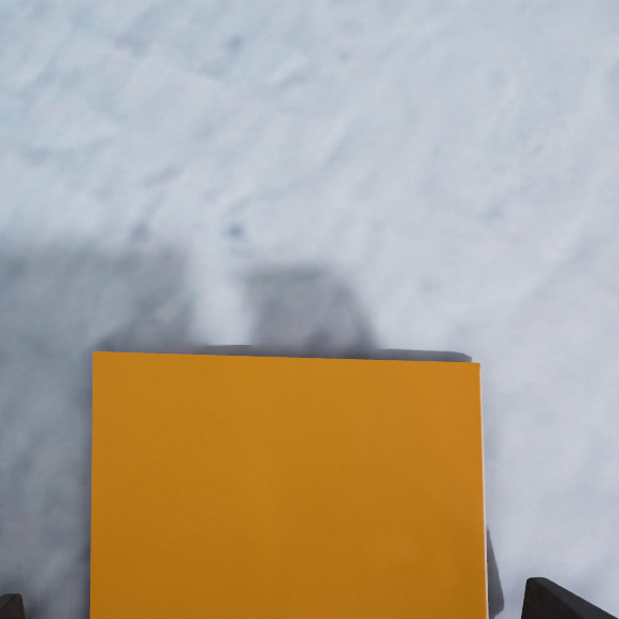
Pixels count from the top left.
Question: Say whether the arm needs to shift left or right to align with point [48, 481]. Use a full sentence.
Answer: For alignment with point [48, 481], the direction of travel is left.

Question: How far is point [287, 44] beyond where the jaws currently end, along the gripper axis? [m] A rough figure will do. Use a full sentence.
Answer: For the fingertips to be even with point [287, 44], the arm must advance 0.05 m.

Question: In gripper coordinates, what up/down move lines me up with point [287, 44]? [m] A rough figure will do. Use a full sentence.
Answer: The up/down move of the end effector in its own frame that lines it up with point [287, 44] is 0.10 m up.

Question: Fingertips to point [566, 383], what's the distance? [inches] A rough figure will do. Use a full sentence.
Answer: The distance separating point [566, 383] from the fingertips is 3 in.

